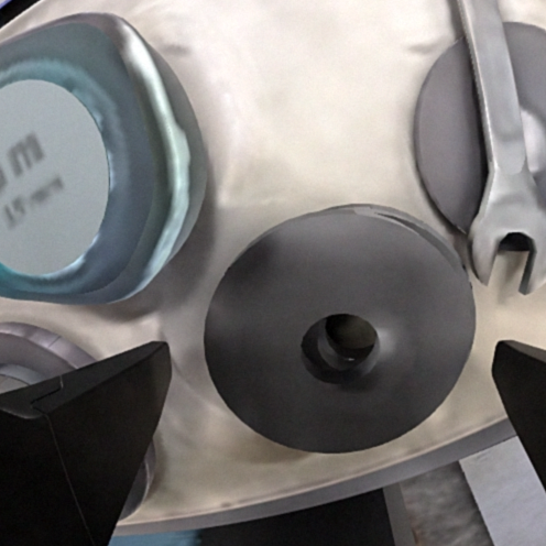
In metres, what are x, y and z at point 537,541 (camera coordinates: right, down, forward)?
(0.922, 0.995, 1.138)

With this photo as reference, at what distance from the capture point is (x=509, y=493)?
1052 millimetres

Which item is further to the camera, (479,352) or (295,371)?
(479,352)

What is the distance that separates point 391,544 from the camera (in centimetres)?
22.0

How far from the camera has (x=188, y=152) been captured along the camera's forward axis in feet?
0.312

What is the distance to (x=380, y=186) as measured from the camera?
124mm

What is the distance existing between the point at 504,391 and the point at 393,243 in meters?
0.048

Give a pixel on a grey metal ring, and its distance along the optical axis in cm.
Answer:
(284, 259), 10.7 cm

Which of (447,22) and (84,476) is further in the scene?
(447,22)

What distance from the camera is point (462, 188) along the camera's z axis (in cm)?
11.5

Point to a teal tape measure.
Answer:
[82,115]

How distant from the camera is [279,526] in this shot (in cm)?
27.1

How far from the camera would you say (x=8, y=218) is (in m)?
0.091

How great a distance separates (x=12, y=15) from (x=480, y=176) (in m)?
0.186

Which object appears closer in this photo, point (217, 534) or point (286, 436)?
point (286, 436)

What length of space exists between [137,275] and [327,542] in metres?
0.237

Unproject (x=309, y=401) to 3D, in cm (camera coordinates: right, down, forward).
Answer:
(1.0, 3.7, 12.0)

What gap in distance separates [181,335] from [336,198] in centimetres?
6.8

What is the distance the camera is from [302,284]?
0.109 m
